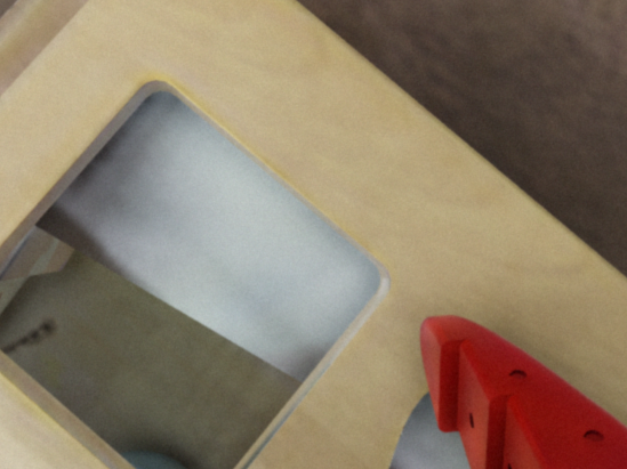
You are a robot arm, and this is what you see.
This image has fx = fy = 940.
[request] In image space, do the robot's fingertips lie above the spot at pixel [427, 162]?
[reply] No.
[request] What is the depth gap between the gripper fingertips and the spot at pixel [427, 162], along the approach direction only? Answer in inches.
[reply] Approx. 0.9 inches.
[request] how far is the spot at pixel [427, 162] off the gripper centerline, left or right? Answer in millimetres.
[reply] 23 millimetres right, approximately.
